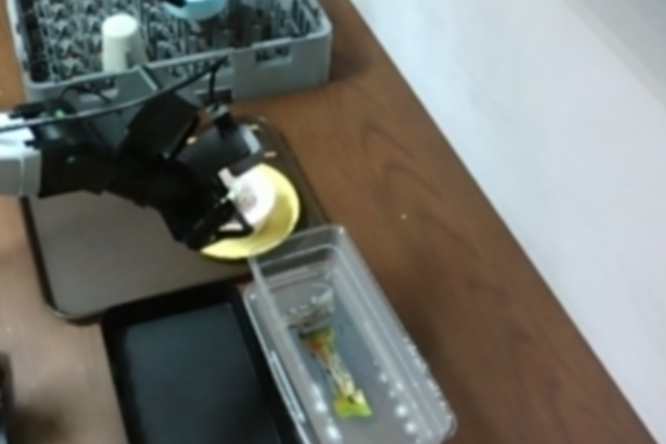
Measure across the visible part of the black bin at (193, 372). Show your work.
Physical size ~ 18.6 cm
Edges: (120, 411), (267, 369)
Size in pixels = sqrt((267 - 120)**2 + (411 - 369)**2) = 153 px
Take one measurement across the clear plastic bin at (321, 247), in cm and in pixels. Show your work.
Physical size ~ 15.1 cm
Edges: (292, 382), (403, 329)
Size in pixels = sqrt((403 - 292)**2 + (382 - 329)**2) = 123 px
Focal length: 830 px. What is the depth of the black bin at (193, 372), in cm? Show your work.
Depth = focal length * physical size / size in pixels = 830 * 18.6 / 153 = 100.9 cm
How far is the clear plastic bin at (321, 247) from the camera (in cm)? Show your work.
Depth = focal length * physical size / size in pixels = 830 * 15.1 / 123 = 101.9 cm
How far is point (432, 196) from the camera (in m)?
1.24
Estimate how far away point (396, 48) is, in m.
1.41
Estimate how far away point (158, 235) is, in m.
1.19
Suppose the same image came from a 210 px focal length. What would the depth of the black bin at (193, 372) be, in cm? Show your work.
Depth = focal length * physical size / size in pixels = 210 * 18.6 / 153 = 25.5 cm
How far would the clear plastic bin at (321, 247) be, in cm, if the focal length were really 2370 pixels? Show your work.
Depth = focal length * physical size / size in pixels = 2370 * 15.1 / 123 = 291.0 cm
